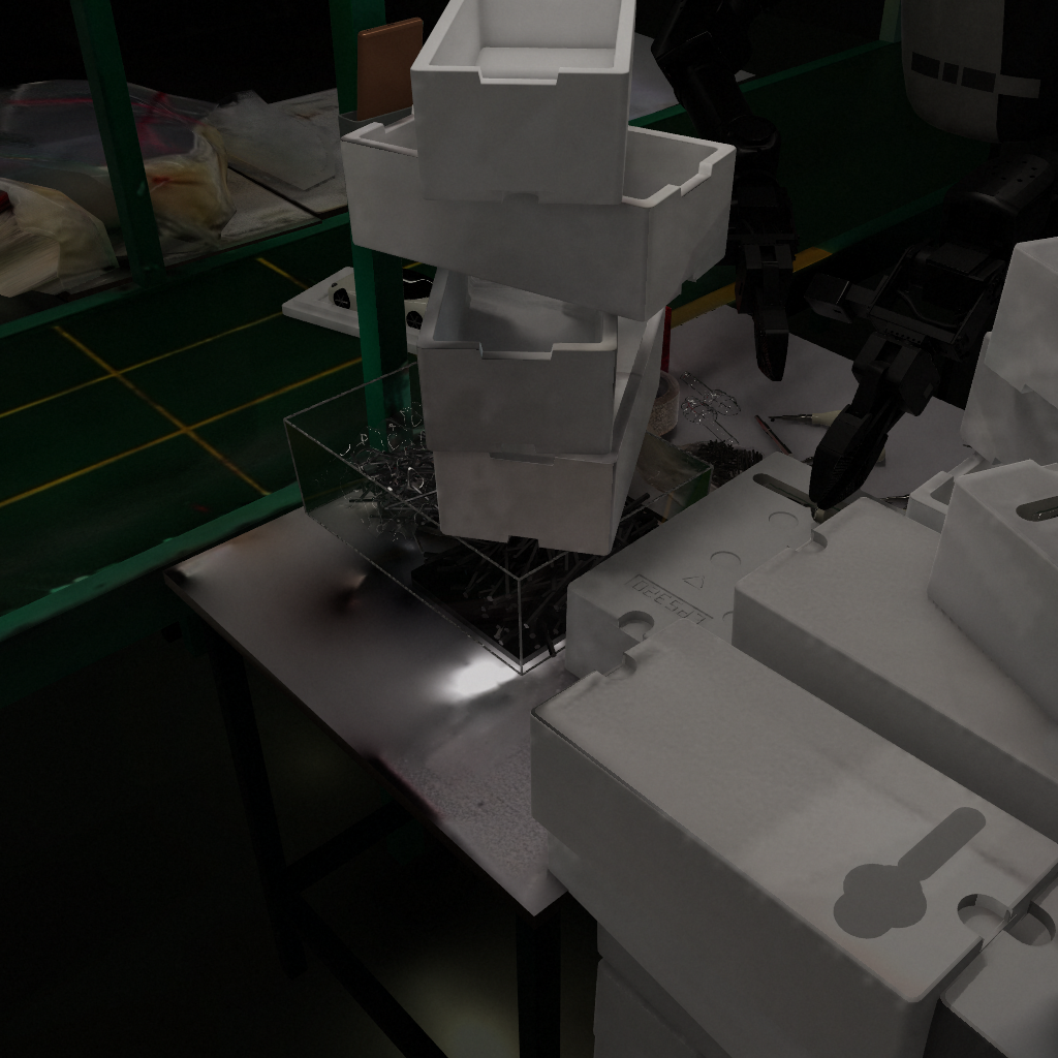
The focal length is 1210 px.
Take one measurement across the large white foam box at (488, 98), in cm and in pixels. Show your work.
True size: about 17.0 cm
Opposite edges: (412, 97), (630, 102)
Size in the image = sqrt((630 - 412)^2 + (102 - 97)^2) = 218 px
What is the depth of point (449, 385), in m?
1.04
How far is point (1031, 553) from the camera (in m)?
0.80
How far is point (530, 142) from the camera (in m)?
0.96
